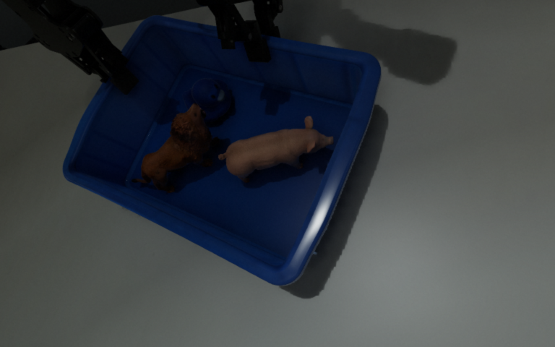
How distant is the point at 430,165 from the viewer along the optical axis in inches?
11.32

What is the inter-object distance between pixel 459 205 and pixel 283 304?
6.47 inches

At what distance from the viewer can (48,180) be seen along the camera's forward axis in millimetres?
434

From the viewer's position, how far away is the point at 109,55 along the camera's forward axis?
282 millimetres

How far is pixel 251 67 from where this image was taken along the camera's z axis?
0.333 m

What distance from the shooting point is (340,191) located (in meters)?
0.235

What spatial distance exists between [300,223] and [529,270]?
170mm

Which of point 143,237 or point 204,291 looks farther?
point 143,237

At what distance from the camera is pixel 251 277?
0.307 m

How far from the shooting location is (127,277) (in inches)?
13.75

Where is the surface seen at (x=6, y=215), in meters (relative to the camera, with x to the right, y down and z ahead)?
(-0.346, 0.053, 0.438)

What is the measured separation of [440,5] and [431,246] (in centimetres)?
23.3

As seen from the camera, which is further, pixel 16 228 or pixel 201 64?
pixel 16 228

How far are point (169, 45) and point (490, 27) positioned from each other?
1.019 feet

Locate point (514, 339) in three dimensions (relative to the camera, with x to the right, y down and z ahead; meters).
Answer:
(0.161, 0.113, 0.233)

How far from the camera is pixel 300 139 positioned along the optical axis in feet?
0.910

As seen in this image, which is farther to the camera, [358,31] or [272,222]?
[358,31]
